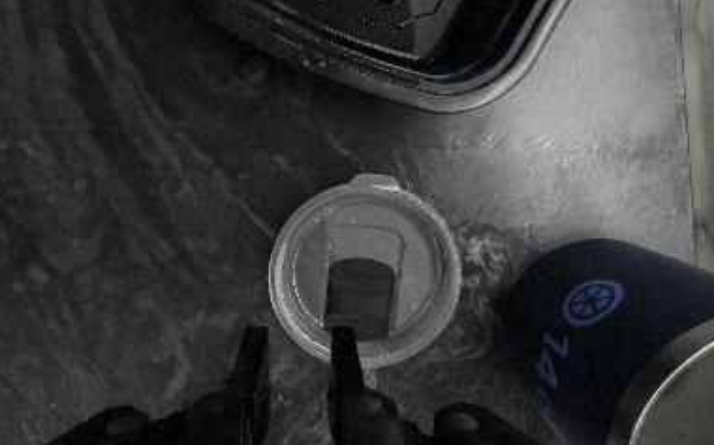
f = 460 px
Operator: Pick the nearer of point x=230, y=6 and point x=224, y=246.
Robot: point x=230, y=6
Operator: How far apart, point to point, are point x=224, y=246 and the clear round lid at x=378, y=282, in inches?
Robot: 3.0
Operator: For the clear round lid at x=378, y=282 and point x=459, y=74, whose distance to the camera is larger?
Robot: clear round lid at x=378, y=282
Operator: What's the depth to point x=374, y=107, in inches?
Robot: 8.4
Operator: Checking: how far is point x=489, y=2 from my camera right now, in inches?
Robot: 7.6
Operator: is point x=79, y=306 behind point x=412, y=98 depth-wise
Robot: Yes.
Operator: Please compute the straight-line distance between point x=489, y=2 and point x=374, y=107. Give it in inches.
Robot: 2.5
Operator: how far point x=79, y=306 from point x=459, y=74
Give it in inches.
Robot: 8.3
